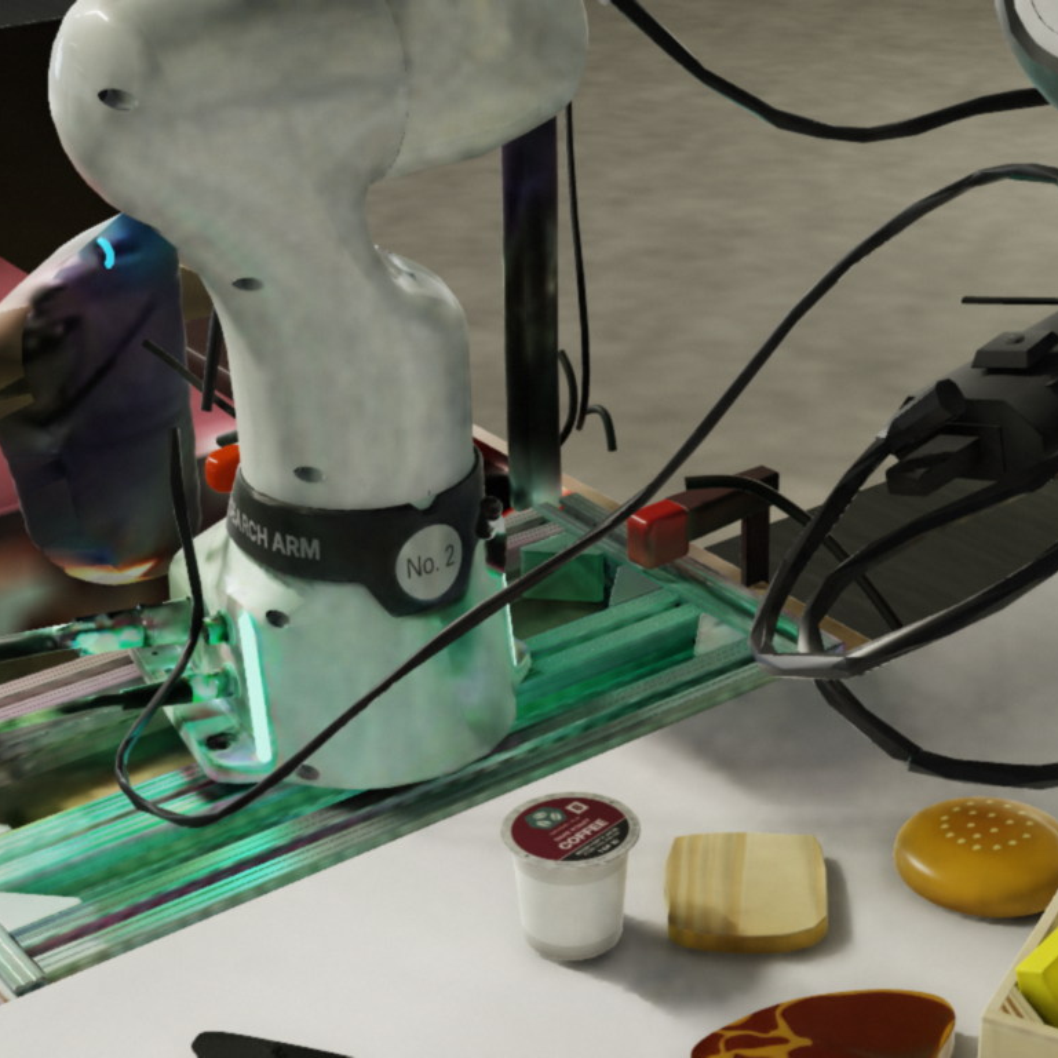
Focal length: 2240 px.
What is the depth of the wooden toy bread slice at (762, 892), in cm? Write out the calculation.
True size ≈ 6.1 cm
Edges: (664, 892), (827, 892)
Apparent size = 827 − 664 = 163 px
Distance = focal length × true size ÷ apparent size = 2240 × 6.1 ÷ 163 = 83.8 cm
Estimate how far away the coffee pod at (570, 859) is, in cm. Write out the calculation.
True size ≈ 6.1 cm
Edges: (570, 792), (570, 960)
Apparent size = 960 − 792 = 168 px
Distance = focal length × true size ÷ apparent size = 2240 × 6.1 ÷ 168 = 81.3 cm
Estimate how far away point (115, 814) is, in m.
1.070
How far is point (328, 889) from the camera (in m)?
0.853
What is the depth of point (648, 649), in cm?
122.9
